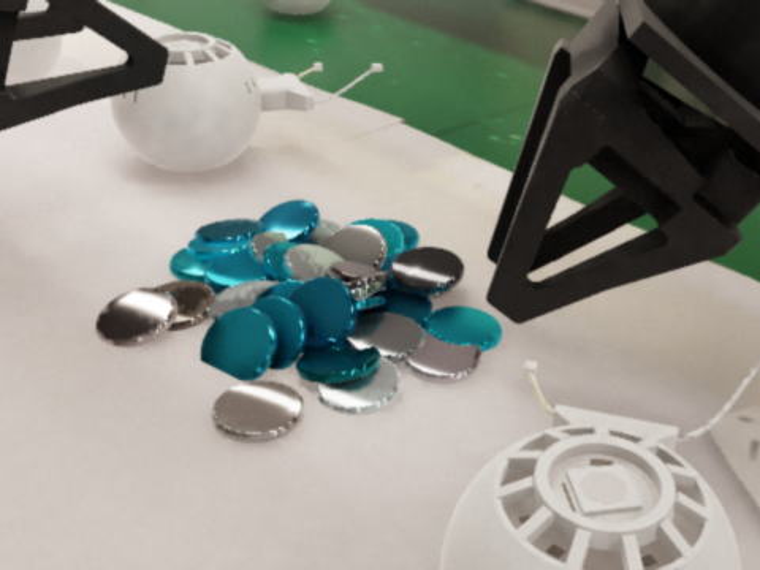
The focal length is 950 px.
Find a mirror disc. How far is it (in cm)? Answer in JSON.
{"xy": [439, 325], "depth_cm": 33.4}
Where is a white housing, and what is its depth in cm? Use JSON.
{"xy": [205, 76], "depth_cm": 40.3}
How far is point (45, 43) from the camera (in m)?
0.483
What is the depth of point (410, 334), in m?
0.325
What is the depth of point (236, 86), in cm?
41.3
